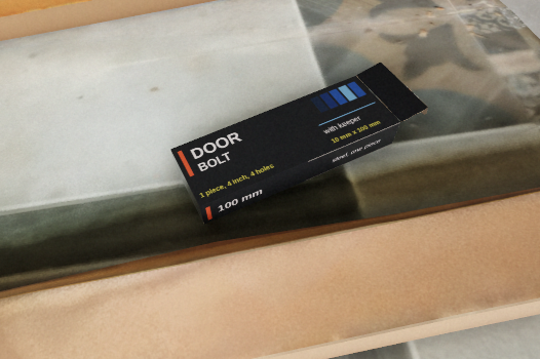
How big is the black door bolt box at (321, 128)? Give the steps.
True size ≈ 15.3 cm
Edge pixels: (185, 187), (411, 90)
Size in the image = √((411 - 185)² + (187 - 90)²) = 246 px
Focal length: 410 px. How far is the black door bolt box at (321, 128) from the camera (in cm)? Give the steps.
Depth = focal length × true size / size in the image = 410 × 15.3 / 246 = 25.5 cm
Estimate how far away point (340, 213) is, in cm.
24.2
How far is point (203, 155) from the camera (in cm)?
24.9
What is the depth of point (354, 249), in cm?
19.7
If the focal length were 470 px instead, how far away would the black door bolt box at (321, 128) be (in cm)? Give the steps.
Depth = focal length × true size / size in the image = 470 × 15.3 / 246 = 29.2 cm
